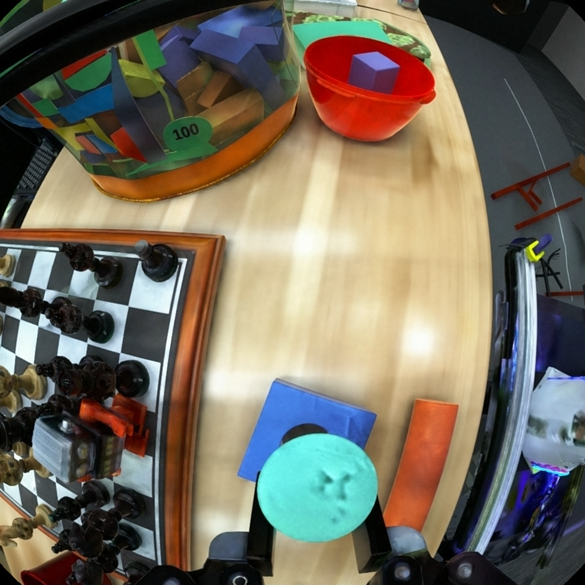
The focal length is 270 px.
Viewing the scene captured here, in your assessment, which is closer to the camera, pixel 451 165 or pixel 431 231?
pixel 431 231

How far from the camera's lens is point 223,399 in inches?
7.97

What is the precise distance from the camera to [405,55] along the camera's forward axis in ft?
0.704

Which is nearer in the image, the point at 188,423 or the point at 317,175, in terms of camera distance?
the point at 188,423

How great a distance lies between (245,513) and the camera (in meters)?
0.177

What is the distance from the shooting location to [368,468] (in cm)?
7.0

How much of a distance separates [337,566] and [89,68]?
1.425 ft

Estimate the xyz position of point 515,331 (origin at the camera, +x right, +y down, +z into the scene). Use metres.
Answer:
(0.356, 0.062, 0.336)

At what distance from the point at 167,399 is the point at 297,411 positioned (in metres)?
0.099

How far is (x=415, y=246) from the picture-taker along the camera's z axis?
0.236m

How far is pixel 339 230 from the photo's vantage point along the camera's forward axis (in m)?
0.238

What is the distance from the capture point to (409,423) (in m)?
0.197

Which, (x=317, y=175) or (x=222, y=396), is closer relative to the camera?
(x=222, y=396)

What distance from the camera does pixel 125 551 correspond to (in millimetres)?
141

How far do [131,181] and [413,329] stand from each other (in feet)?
0.956

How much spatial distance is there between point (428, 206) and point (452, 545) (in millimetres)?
542

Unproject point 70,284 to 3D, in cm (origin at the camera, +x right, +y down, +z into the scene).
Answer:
(-21.3, -0.7, 20.4)

